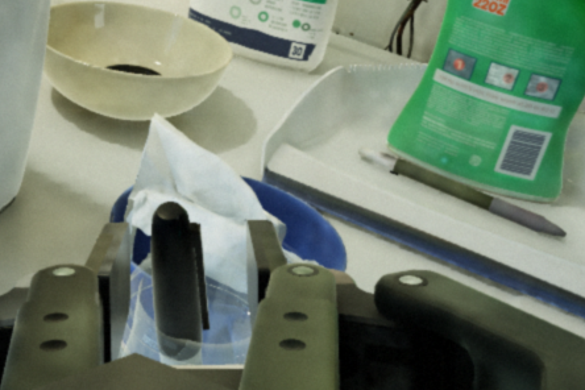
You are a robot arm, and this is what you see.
Straight-line range from the fingertips to the beige bowl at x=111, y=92: 30.9 centimeters.
Seen from the wrist camera, the surface at x=444, y=190 is offset from the fingertips by 16.3 centimeters to the right.
The remaining forward travel before the fingers are even with the surface at x=444, y=190 is 31.9 centimeters.
The left/right gap between the gripper fingers and the green spray bottle seen at x=515, y=15 measures 20.1 centimeters to the right.
To be level with the green spray bottle seen at x=515, y=15, the gripper must still advance 31.3 centimeters.
The distance from the fingertips to the pen seen at x=423, y=177 is 36.3 centimeters.
